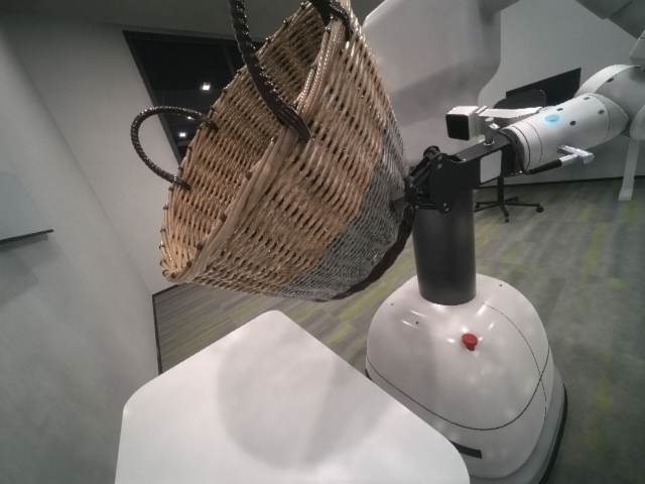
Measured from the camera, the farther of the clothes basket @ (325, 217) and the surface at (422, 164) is the surface at (422, 164).
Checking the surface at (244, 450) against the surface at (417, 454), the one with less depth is the surface at (417, 454).
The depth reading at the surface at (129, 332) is 48.7 inches.
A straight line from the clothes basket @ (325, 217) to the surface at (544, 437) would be 36.4 inches long.
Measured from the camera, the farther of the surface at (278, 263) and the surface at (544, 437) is the surface at (544, 437).
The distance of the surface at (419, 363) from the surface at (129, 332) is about 56.4 inches.
